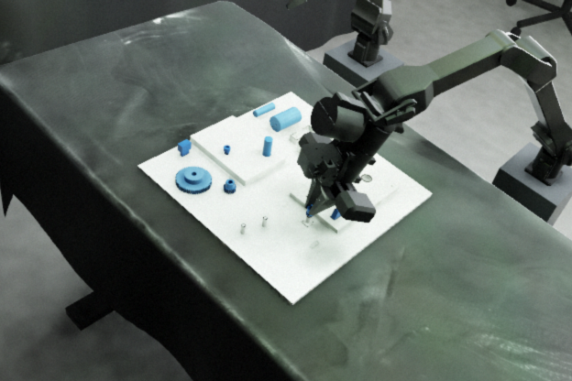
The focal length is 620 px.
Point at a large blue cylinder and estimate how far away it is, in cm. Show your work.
Pixel: (281, 122)
Edges: (270, 126), (300, 112)
Size in the image = √((300 − 270)² + (126 − 112)²) = 33 px
Actual size ≈ 6.6 cm
Depth = focal length × actual size / size in the image = 620 × 6.6 / 33 = 124.0 cm
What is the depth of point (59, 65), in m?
1.25
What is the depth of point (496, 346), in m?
0.98
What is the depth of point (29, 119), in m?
1.14
